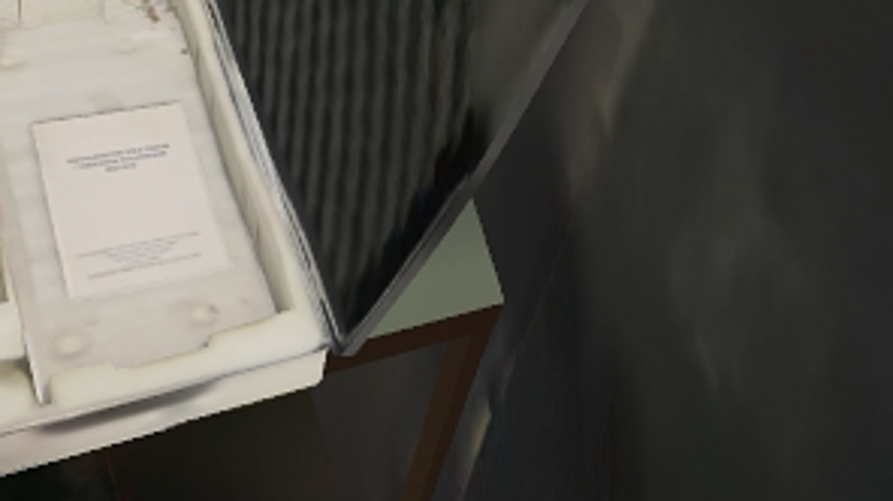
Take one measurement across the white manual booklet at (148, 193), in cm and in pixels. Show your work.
True size ≈ 15.9 cm
Edges: (51, 214), (207, 181)
Size in pixels = √((207 - 51)² + (214 - 181)²) = 159 px
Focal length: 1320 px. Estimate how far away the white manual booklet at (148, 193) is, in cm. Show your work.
Depth = focal length × true size / size in pixels = 1320 × 15.9 / 159 = 132.0 cm
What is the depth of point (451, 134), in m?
1.165
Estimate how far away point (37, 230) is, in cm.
133.0
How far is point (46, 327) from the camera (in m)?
1.255
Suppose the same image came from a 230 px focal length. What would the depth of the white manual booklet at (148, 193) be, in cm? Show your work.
Depth = focal length × true size / size in pixels = 230 × 15.9 / 159 = 23.0 cm
